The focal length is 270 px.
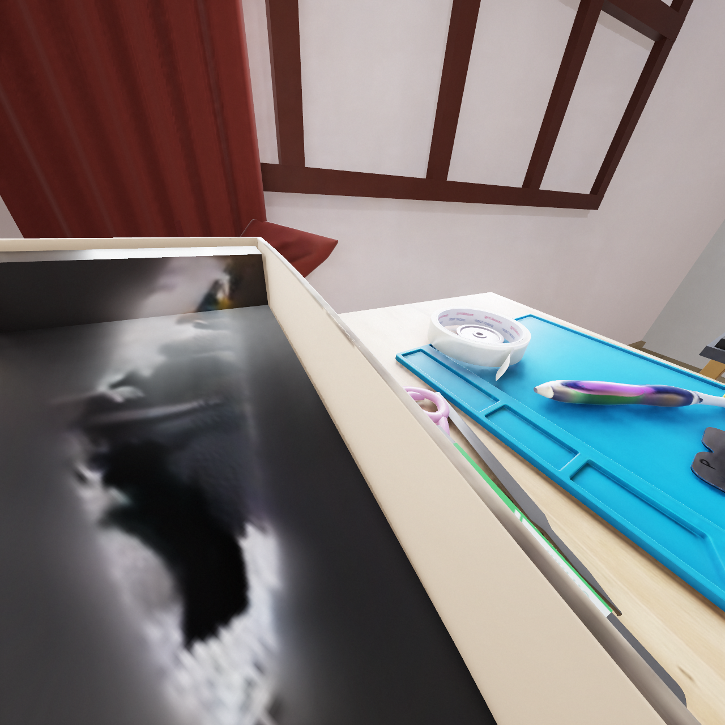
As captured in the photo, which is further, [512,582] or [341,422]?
[341,422]

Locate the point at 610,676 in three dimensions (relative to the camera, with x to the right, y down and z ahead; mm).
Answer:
(23, 29, 25)

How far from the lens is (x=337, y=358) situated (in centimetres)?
8.6

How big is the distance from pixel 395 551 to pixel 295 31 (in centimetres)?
77.6

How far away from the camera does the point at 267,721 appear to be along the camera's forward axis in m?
0.045

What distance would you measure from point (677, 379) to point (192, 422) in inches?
15.42

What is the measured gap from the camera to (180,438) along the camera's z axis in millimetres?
91

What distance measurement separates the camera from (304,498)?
0.077 metres

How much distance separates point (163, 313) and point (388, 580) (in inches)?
7.21

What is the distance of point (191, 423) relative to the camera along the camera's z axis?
0.317 ft

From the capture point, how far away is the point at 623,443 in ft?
0.607

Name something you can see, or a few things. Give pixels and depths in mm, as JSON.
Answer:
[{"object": "white tape roll", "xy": [478, 317], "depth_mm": 316}, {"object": "toothbrush", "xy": [556, 390], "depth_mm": 207}]

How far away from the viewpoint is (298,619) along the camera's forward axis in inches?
2.17

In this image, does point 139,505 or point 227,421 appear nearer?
point 139,505

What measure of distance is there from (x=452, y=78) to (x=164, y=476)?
36.61 inches

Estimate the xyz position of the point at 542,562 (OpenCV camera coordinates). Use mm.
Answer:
(20, 22, 31)

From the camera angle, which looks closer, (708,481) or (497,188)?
(708,481)

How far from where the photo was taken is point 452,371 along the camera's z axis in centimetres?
24.4
